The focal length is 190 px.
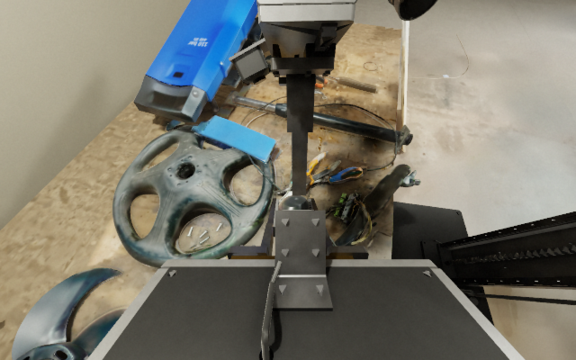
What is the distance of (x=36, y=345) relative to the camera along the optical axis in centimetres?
33.5

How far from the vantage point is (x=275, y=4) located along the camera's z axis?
8.0 cm

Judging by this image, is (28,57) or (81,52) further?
(81,52)

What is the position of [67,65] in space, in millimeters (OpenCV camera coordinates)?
(-780, -405, 663)

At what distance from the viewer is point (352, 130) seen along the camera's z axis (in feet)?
1.895

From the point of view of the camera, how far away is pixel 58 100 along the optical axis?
26.14 inches

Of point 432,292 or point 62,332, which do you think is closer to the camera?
point 432,292

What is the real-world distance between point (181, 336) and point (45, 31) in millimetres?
1044

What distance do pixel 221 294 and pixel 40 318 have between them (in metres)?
0.547

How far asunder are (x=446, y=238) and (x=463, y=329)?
952mm

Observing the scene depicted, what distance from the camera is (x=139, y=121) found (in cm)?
63.2

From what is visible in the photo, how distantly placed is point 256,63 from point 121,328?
0.569ft

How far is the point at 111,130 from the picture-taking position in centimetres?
61.2

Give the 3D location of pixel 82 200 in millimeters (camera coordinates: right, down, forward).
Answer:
(-546, 54, 498)

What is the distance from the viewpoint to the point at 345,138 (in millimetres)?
591

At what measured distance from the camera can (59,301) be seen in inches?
14.67

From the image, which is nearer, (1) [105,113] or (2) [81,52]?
(2) [81,52]
